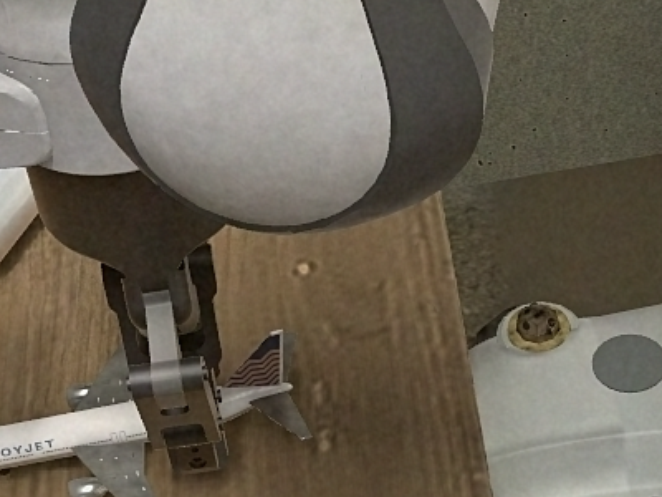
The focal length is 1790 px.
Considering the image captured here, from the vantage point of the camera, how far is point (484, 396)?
134.5 cm

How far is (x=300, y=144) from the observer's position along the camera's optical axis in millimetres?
403

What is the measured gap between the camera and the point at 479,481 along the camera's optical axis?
2.226 ft

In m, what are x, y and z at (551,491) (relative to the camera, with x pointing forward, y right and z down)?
(1.308, 0.156, 0.172)

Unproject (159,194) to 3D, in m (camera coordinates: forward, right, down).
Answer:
(0.569, -0.055, -0.017)

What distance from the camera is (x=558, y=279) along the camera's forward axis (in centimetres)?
189.1

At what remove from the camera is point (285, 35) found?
0.389 m

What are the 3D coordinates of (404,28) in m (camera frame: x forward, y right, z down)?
(0.392, 0.016, -0.048)

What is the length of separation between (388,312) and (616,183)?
126.6cm

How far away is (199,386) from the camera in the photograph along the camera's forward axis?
59.1 cm

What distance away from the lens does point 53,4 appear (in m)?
0.508

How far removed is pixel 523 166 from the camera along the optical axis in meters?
1.991

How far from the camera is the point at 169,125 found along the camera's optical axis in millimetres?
409

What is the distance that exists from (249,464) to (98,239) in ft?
0.499
